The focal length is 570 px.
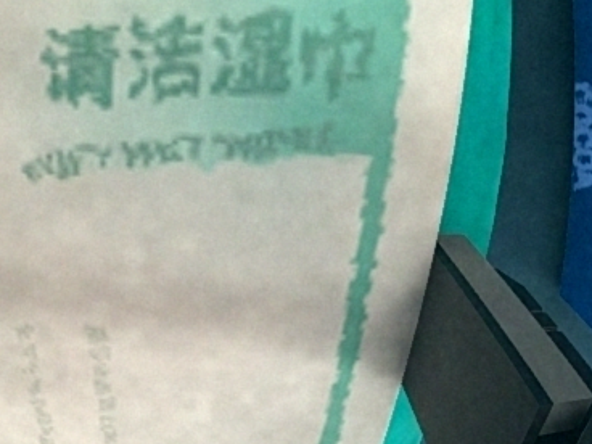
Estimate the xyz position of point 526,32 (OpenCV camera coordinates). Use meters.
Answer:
(0.049, -0.038, 0.108)

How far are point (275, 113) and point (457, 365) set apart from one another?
35mm

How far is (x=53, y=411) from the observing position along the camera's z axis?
0.073 metres

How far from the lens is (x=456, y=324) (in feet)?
0.213

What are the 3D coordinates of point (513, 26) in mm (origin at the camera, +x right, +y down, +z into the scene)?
(46, -39, 107)

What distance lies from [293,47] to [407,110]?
0.015m

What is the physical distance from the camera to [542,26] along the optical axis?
10.8 centimetres

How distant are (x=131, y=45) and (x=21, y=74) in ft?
0.040

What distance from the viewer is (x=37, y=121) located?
0.056 m

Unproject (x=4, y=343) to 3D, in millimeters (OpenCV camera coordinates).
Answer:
(-38, 16, 67)

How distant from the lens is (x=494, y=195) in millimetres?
87

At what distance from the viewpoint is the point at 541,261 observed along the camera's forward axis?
134 millimetres

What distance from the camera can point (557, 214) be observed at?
0.129 meters

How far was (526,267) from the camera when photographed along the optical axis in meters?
0.134

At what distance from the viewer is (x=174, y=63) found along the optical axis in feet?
0.184
